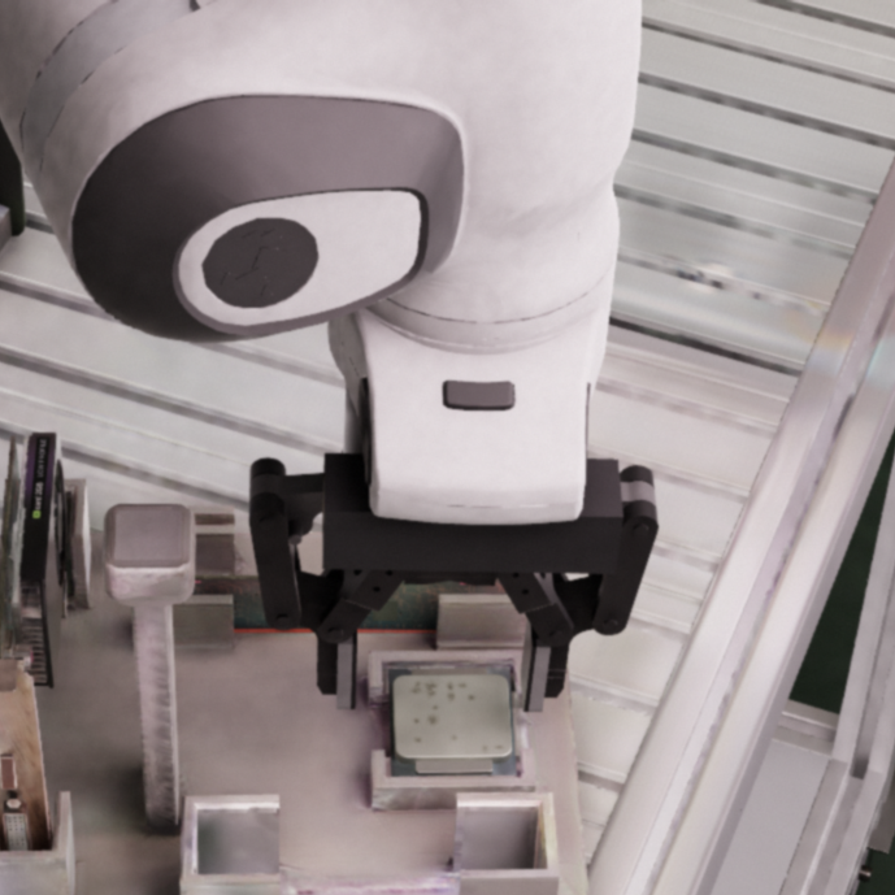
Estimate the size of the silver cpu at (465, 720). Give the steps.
True size ≈ 4.5 cm
Opposite edges: (389, 722), (512, 720)
Size in pixels = √((512 − 389)² + (722 − 720)²) = 123 px
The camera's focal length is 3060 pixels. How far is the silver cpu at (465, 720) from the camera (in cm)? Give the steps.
Distance = focal length × true size / size in pixels = 3060 × 4.5 / 123 = 112.0 cm
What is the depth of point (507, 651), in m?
1.14
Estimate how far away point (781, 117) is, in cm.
140.0
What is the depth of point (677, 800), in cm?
113.5
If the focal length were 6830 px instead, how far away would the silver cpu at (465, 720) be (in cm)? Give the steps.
Distance = focal length × true size / size in pixels = 6830 × 4.5 / 123 = 249.9 cm
